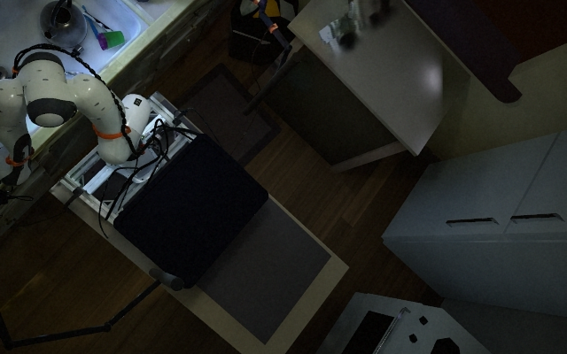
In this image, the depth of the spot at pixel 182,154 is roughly 1.83 m.
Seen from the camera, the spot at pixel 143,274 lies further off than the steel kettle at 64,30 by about 0.79 m.
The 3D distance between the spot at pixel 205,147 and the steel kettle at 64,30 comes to 0.81 m.
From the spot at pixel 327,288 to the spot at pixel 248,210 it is 0.57 m.
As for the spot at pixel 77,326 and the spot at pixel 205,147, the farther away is the spot at pixel 77,326.
